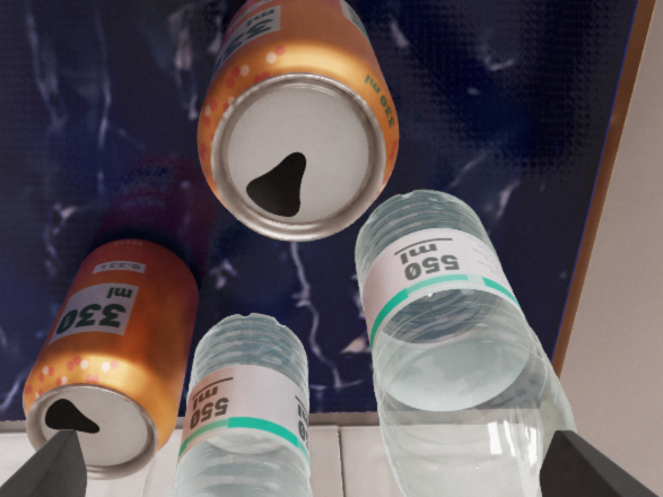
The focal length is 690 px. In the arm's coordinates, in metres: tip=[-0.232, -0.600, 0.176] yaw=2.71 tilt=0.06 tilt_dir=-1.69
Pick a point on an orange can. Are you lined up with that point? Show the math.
Orange can: pixel (289, 80)
Where the gripper would land: (303, 196)
Error right in the image ≈ -0.005 m
Error up in the image ≈ 0.036 m
Image right, in the arm's axes = (cos(yaw), sin(yaw)) = (cos(2.71), sin(2.71)) = (-0.908, 0.418)
Image up, in the arm's axes = (-sin(yaw), cos(yaw)) = (-0.418, -0.908)
Move = error right * image right + error up * image up = -0.005 * (-0.908, 0.418) + 0.036 * (-0.418, -0.908) = (-0.011, -0.035) m
Goal = tip + move = (-0.232, -0.600) + (-0.011, -0.035) = (-0.243, -0.635) m
Distance to move = sqrt((-0.011)^2 + (-0.035)^2) = 0.037 m
Lined up (within 0.02 m)? 0.037 >= 0.02, so no
